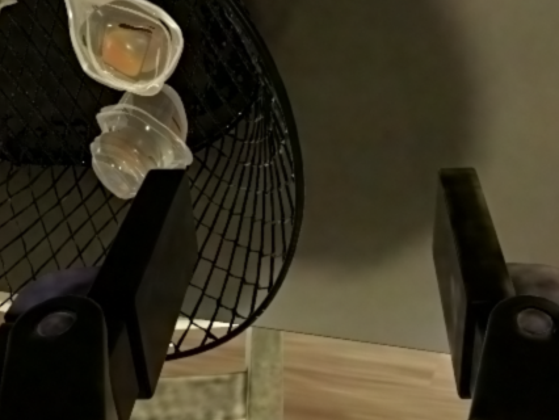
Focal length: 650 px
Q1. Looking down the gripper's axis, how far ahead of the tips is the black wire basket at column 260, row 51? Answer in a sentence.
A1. The axial distance from the jaws to the black wire basket at column 260, row 51 is 1.6in.

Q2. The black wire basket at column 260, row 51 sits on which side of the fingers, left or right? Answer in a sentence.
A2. The side of the gripper that the black wire basket at column 260, row 51 is on is the left.

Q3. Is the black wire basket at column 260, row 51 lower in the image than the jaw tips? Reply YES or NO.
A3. NO.

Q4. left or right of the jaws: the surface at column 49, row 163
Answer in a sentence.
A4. With respect to the fingers, the surface at column 49, row 163 is located on the left.

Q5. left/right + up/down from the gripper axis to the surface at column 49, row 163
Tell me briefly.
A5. The gripper should go 5.1in left and 3.0in down.

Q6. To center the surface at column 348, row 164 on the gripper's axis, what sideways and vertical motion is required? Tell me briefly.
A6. It's 0.3in right and 3.2in down.

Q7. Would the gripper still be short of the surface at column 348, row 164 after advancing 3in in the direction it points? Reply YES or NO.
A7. YES

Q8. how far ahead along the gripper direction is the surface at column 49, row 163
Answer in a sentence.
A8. Depth-wise, along the approach, the surface at column 49, row 163 lies in front of the fingers by 5.7in.

